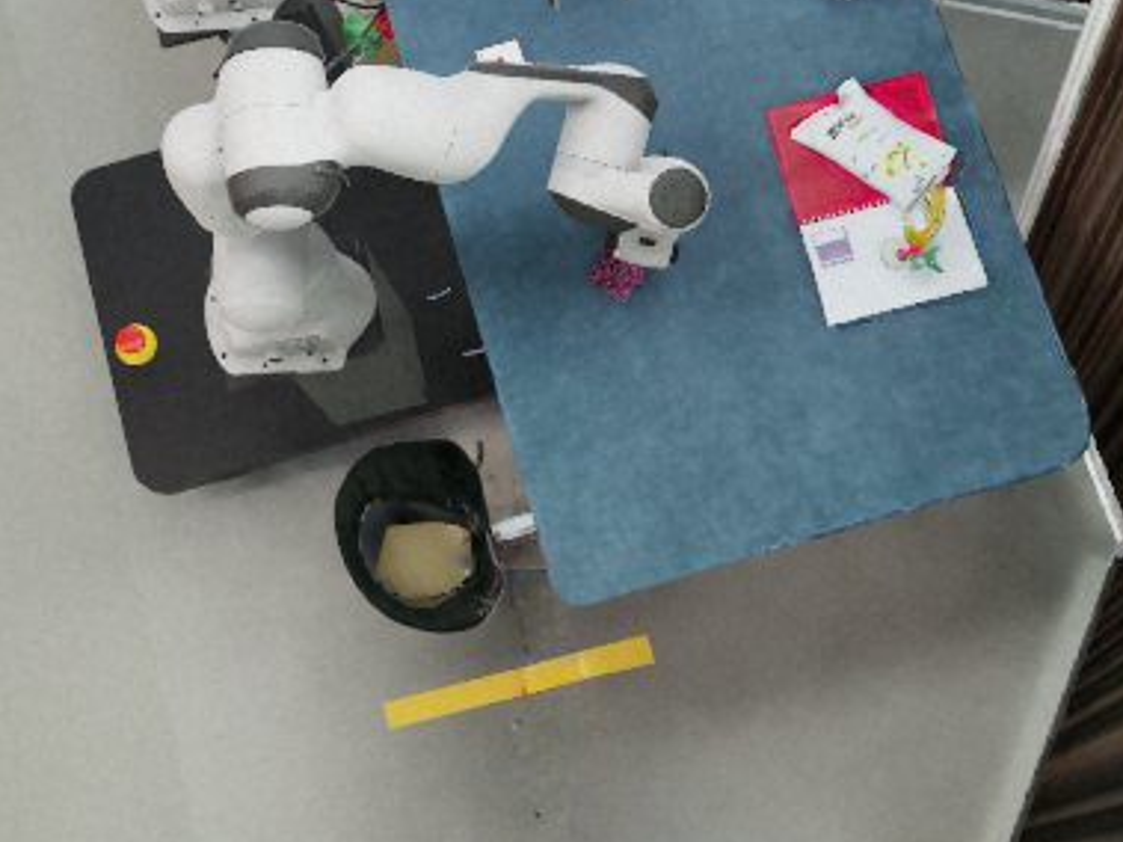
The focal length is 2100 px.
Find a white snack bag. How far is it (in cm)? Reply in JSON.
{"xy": [866, 143], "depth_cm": 280.9}
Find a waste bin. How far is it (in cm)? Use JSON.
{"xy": [389, 511], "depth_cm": 325.1}
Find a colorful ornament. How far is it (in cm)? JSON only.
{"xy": [899, 250], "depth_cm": 277.7}
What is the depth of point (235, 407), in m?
3.332
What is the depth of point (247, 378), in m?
2.756
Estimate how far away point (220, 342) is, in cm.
276.6
